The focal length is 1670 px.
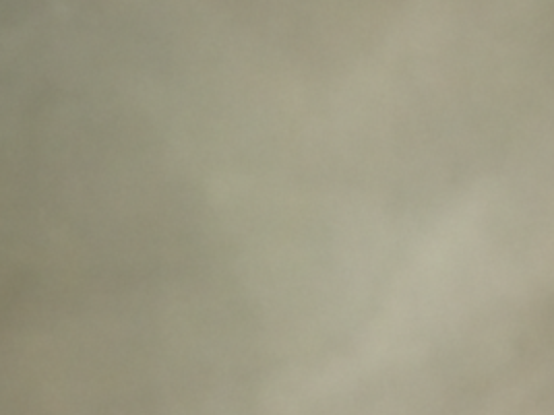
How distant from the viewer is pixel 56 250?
362mm

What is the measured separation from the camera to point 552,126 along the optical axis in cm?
39.5

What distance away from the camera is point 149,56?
0.348 m

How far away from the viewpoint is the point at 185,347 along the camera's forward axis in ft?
1.269

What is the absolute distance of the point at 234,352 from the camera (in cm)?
39.2

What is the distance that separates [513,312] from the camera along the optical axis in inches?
16.48

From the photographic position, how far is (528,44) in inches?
14.98

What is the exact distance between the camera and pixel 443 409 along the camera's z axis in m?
0.426

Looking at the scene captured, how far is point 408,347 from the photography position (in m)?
0.411
